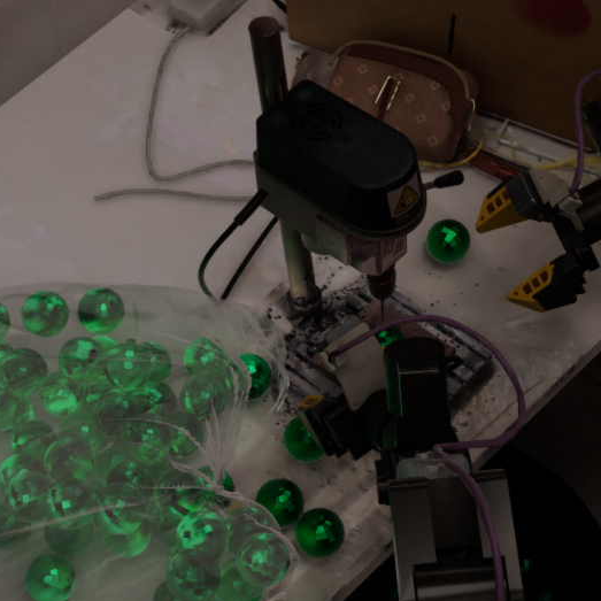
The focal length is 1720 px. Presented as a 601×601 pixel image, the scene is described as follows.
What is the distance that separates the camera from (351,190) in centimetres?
160.3

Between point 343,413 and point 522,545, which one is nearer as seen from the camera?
point 343,413

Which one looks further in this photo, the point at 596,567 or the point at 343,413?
the point at 596,567

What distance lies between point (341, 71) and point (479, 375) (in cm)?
46.1

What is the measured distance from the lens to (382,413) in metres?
1.633

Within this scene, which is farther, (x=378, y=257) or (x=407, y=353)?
(x=378, y=257)

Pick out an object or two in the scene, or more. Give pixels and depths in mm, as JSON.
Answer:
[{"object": "white power strip", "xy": [190, 2], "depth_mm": 2242}]

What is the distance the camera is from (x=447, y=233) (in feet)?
6.383

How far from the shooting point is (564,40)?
1967 mm

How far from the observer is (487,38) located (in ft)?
6.663

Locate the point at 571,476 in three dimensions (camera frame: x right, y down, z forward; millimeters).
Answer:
(421, 273, 2657)

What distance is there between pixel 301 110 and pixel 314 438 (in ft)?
1.079

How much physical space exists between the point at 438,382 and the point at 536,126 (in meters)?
0.650

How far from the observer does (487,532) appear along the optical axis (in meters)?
1.241

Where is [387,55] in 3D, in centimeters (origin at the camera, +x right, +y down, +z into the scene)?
(10.7, -30.0, 210.2)

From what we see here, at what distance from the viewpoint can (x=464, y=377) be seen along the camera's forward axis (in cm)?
186.0

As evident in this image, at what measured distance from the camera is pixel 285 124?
5.405 ft

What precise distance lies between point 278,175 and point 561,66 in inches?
19.02
